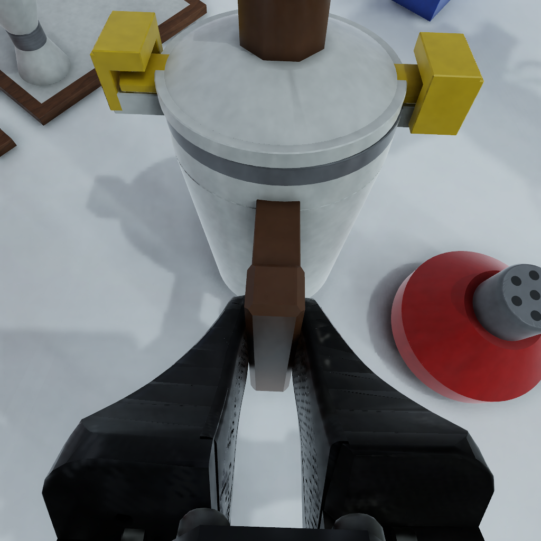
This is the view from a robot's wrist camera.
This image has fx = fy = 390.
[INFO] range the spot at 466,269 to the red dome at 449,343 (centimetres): 3.4
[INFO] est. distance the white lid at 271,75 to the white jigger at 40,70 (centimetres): 20.1
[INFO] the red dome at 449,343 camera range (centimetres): 16.3
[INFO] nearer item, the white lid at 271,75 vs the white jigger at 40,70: white lid
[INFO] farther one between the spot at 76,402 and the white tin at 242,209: spot at 76,402
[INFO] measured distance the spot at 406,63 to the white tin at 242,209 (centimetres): 23.0
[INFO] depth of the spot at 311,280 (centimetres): 16.0
